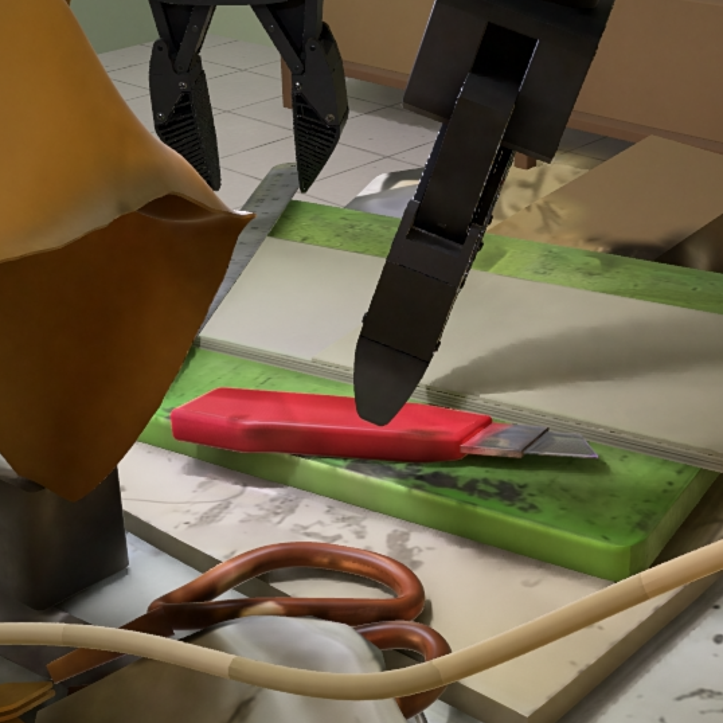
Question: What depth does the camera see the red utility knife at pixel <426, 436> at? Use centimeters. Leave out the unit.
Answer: 54.8

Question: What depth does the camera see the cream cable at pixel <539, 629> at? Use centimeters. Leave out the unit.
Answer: 22.4

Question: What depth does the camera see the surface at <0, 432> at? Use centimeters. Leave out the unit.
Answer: 50.7

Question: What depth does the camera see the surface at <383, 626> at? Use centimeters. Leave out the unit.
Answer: 47.1

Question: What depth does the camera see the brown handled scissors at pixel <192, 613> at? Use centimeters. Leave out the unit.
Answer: 47.6

